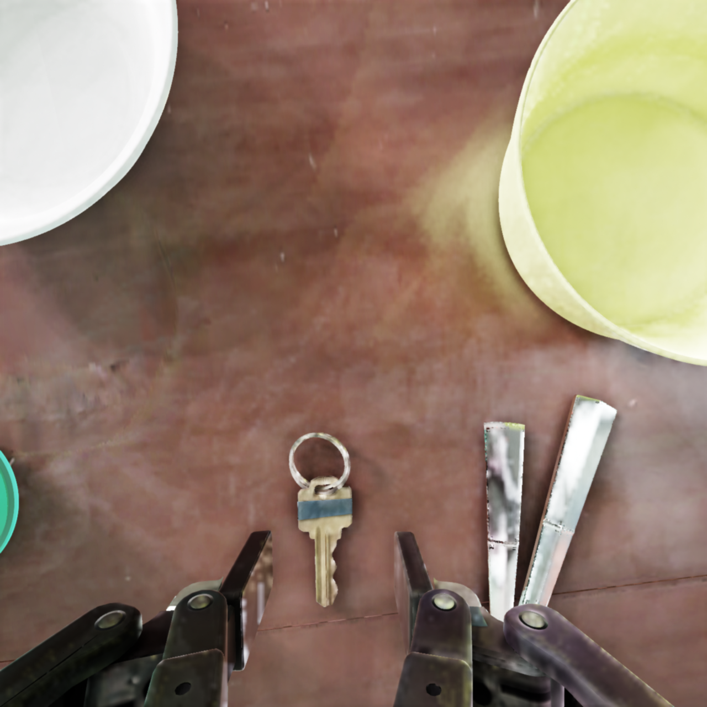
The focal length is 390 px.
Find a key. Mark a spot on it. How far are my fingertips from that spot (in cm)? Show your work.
Where the fingertips would meet: pixel (332, 554), depth ≈ 13.9 cm
Key: pixel (328, 525), depth ≈ 14.9 cm
Forward = object depth − fingertip depth = 14.9 − 13.9 = 1.0 cm
Right of the fingertips ≈ -0.2 cm
Down from the fingertips ≈ -0.6 cm
Straight-line distance = √(forward² + right² + down²) = √(1.0² + (-0.2)² + (-0.6)²) = 1.2 cm
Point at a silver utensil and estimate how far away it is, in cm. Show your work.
Position in the image: (501, 516)
Edge pixels: (487, 521), (519, 521)
Size in the image = 519 − 487 = 32 px
Physical size ≈ 1.2 cm
Depth = focal length × physical size / size in the image = 390 × 1.2 / 32 = 14.6 cm
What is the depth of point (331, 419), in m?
0.15
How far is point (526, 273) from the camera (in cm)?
13.3
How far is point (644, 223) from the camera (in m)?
0.15
